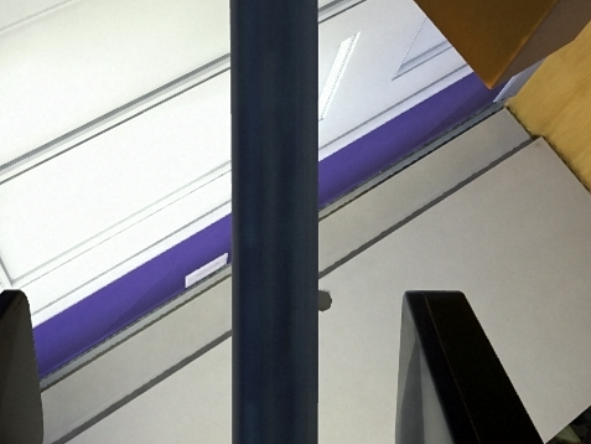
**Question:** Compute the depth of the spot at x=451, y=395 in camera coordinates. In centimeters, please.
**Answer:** 7 centimeters

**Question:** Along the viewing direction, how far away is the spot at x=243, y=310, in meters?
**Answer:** 0.09 meters

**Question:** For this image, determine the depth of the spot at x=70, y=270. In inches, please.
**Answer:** 54 inches

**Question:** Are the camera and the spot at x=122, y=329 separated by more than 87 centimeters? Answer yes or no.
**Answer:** yes

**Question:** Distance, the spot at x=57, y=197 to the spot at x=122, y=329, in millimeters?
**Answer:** 910 millimeters

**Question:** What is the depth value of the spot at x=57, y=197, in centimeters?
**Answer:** 113 centimeters

